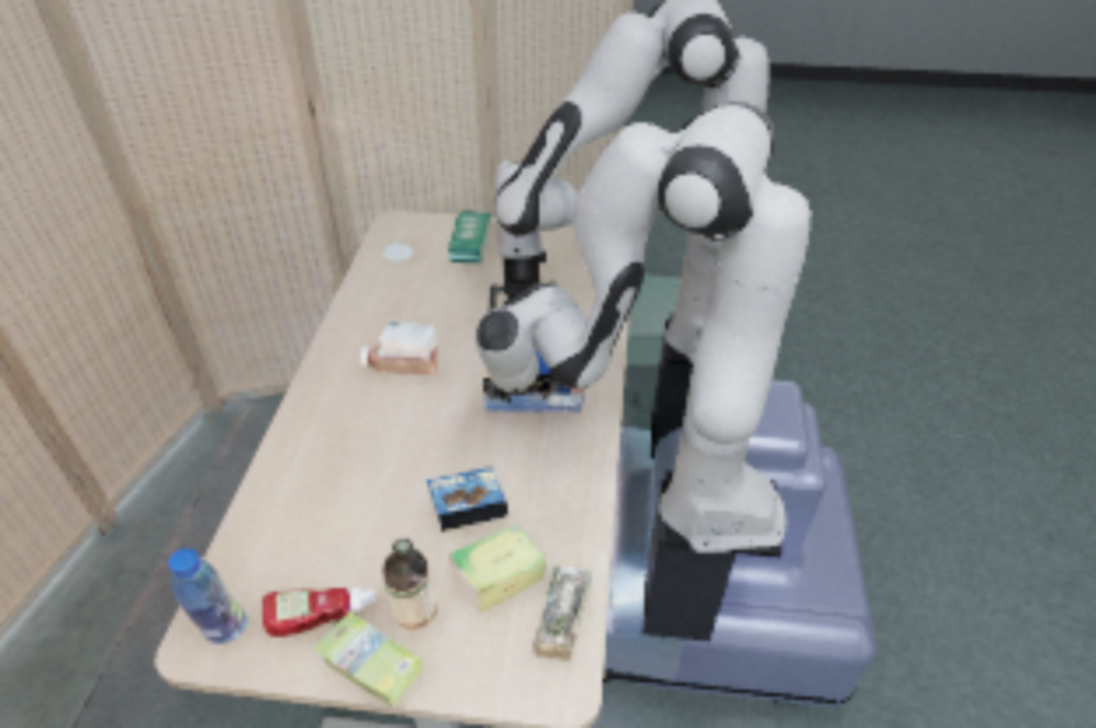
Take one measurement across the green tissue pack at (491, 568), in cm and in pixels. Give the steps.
Physical size ≈ 14.1 cm
Opposite edges: (459, 586), (535, 545)
Apparent size = sqrt((535 - 459)^2 + (586 - 545)^2) = 86 px
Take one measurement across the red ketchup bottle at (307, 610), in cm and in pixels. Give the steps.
Physical size ≈ 13.4 cm
Opposite edges: (262, 616), (349, 605)
Apparent size = sqrt((349 - 262)^2 + (616 - 605)^2) = 88 px
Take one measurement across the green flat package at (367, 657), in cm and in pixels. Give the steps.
Physical size ≈ 15.8 cm
Opposite edges: (329, 631), (409, 687)
Apparent size = sqrt((409 - 329)^2 + (687 - 631)^2) = 98 px
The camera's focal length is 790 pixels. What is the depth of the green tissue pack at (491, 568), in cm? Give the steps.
Depth = focal length * physical size / apparent size = 790 * 14.1 / 86 = 129.5 cm
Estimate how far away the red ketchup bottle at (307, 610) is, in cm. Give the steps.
Depth = focal length * physical size / apparent size = 790 * 13.4 / 88 = 120.3 cm
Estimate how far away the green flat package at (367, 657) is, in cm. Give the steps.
Depth = focal length * physical size / apparent size = 790 * 15.8 / 98 = 127.4 cm
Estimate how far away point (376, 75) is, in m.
2.08
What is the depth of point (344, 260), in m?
2.41
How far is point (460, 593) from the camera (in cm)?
133.2
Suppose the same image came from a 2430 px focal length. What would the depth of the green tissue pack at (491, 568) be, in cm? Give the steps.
Depth = focal length * physical size / apparent size = 2430 * 14.1 / 86 = 398.4 cm
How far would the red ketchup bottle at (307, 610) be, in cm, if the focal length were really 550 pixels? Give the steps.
Depth = focal length * physical size / apparent size = 550 * 13.4 / 88 = 83.8 cm
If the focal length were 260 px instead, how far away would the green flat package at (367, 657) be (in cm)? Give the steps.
Depth = focal length * physical size / apparent size = 260 * 15.8 / 98 = 41.9 cm
